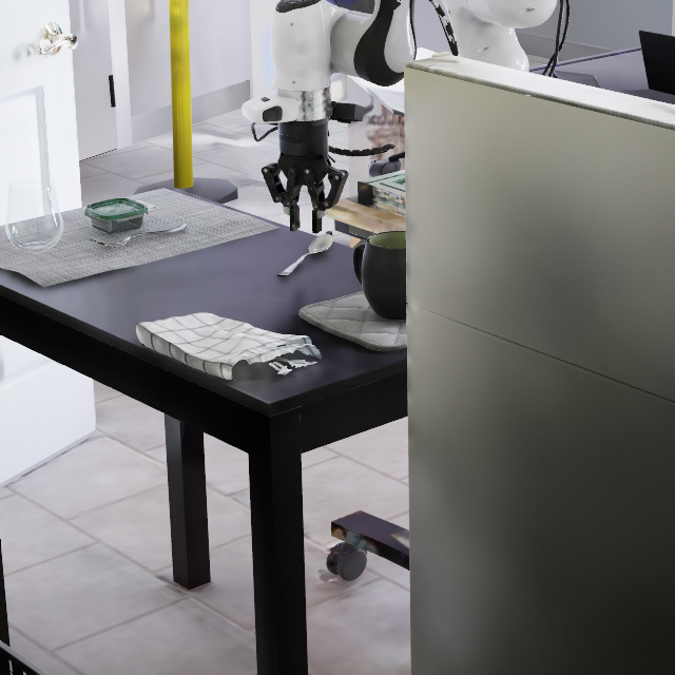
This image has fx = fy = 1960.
Give me the range from the camera to the spot at column 126, row 251. 3.10m
what depth is the grey pot holder at column 335, row 320 at 2.74m
How far away does the glass cup at column 31, row 227 sit from the point where this was shot? 3.05m
Compute the depth of the green lidded container at column 100, row 225 in camera coordinates. 3.18m
what is distance between the silver utensil at column 316, row 247 and the spot at column 126, row 251 0.30m
closer to camera: the white checked towel at column 189, row 344 or the silver utensil at column 316, row 247? the white checked towel
